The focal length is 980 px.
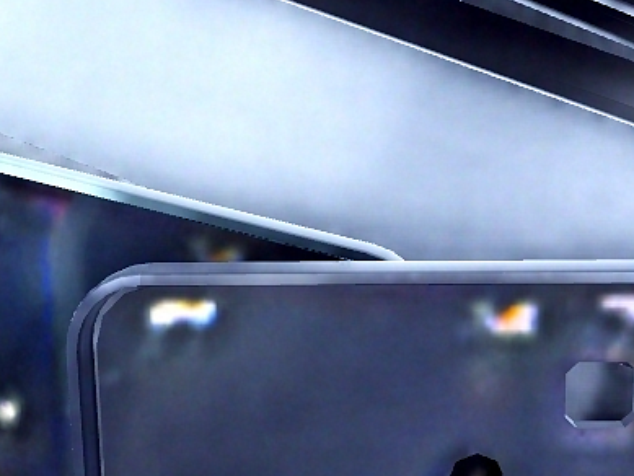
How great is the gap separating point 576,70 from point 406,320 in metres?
0.039

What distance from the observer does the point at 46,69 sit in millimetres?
146

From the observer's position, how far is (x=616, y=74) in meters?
0.121

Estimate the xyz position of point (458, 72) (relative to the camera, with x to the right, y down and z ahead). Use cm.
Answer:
(1.9, -2.2, 13.2)

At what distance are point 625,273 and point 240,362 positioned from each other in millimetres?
45

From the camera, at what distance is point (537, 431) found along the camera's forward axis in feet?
0.371

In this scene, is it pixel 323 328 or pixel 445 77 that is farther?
pixel 445 77

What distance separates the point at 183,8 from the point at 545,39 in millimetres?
51

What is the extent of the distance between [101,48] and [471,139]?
0.179ft

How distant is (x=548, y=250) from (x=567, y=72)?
0.081ft

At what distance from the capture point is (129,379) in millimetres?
115

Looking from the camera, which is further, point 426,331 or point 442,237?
point 442,237

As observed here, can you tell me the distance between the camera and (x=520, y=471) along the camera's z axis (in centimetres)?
11.4

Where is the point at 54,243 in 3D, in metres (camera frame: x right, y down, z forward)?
(-0.034, 0.001, 0.129)

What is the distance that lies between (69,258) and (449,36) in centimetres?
5.6

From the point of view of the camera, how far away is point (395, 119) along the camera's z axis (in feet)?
0.443

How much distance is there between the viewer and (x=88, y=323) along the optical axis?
0.113m

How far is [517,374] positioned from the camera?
0.368ft

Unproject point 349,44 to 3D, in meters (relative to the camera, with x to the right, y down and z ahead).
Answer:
(0.005, -0.027, 0.135)

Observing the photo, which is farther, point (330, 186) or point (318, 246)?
point (330, 186)

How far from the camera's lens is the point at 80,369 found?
0.112 m
